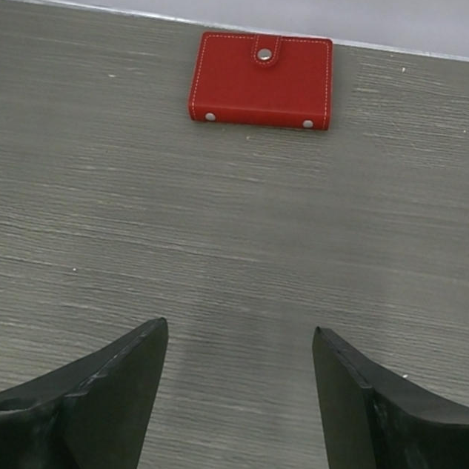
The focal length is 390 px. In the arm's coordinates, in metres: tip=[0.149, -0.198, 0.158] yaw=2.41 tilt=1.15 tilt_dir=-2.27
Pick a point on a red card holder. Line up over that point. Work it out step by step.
Red card holder: at (238, 76)
Going straight down, the gripper lands at: (253, 353)
Offset right in the image ≈ -0.017 m
Offset up in the image ≈ 0.200 m
Image right, in the arm's axes = (cos(yaw), sin(yaw)) = (cos(2.41), sin(2.41)) = (-0.744, 0.668)
Image up, in the arm's axes = (-sin(yaw), cos(yaw)) = (-0.668, -0.744)
Move = offset right × image right + offset up × image up = -0.017 × (-0.744, 0.668) + 0.200 × (-0.668, -0.744) = (-0.121, -0.160) m
Target = tip + move = (0.149, -0.198) + (-0.121, -0.160) = (0.028, -0.358) m
Distance to move = √((-0.121)² + (-0.160)²) = 0.201 m
Lined up to begin with (within 0.02 m)? 0.201 ≥ 0.02, so no
